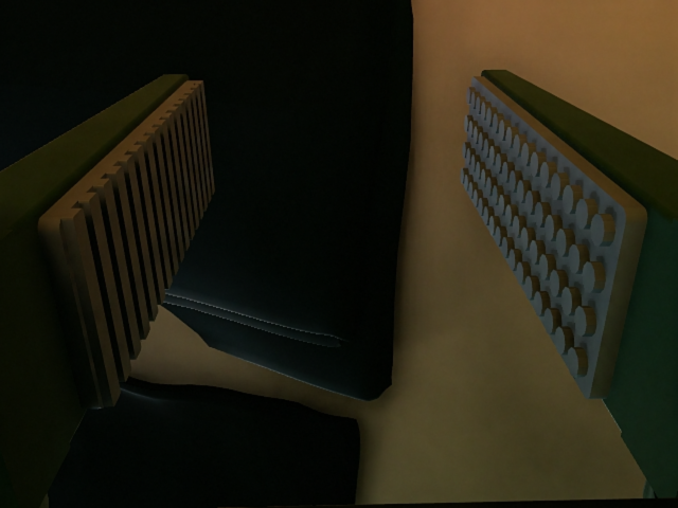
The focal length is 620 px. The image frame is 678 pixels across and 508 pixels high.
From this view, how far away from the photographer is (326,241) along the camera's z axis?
0.512 ft

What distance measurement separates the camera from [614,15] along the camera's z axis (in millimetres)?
130

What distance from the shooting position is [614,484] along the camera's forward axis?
0.180 metres

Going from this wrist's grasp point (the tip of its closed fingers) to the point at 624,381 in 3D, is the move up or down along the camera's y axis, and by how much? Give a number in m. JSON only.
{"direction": "down", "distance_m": 0.036}

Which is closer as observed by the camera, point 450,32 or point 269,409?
point 450,32

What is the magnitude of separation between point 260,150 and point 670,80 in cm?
9.2

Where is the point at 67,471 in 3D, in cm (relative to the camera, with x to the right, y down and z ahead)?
(-10.9, 8.7, 25.0)

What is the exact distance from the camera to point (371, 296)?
0.537ft

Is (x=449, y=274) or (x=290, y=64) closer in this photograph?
(x=290, y=64)

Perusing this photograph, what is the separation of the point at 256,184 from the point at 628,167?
106 mm

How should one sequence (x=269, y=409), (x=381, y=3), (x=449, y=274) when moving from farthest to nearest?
(x=269, y=409), (x=449, y=274), (x=381, y=3)

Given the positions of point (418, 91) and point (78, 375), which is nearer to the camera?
point (78, 375)

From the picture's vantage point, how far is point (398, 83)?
14.4 cm

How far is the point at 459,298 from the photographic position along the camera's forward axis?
0.169m

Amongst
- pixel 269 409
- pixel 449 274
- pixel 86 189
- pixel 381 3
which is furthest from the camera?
pixel 269 409

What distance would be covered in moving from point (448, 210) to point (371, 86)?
0.126ft

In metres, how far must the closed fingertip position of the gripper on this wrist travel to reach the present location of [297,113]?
0.028

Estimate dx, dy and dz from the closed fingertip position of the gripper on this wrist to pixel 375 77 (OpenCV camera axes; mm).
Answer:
(9, -16, 20)

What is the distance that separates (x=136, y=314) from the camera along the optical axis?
0.247 feet

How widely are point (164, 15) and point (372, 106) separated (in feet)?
0.175

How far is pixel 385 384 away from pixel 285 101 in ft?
0.271

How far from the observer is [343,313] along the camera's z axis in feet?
0.537

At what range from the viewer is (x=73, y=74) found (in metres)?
0.158

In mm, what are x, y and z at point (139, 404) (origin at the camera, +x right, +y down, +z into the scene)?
(-70, 53, 218)

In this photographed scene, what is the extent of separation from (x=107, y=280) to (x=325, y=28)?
9.3cm

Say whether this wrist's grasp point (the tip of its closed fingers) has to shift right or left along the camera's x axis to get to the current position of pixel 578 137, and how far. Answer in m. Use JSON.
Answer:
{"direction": "right", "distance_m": 0.029}

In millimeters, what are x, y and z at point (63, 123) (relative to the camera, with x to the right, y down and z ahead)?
(-73, -35, 165)
